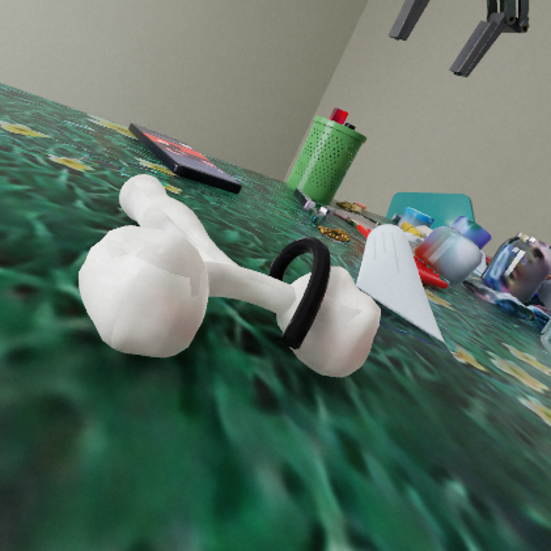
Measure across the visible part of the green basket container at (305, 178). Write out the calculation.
Real span ≈ 7.1 cm
Opposite edges: (302, 149), (346, 171)
Apparent span = sqrt((346 - 302)^2 + (171 - 149)^2) = 49 px
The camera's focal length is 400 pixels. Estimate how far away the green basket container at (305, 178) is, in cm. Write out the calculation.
Depth = focal length * real span / apparent span = 400 * 7.1 / 49 = 58.0 cm
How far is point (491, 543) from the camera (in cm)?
9.1
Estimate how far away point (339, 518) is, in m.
0.080
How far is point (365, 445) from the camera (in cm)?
10.6
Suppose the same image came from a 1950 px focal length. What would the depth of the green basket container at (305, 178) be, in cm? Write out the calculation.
Depth = focal length * real span / apparent span = 1950 * 7.1 / 49 = 282.6 cm
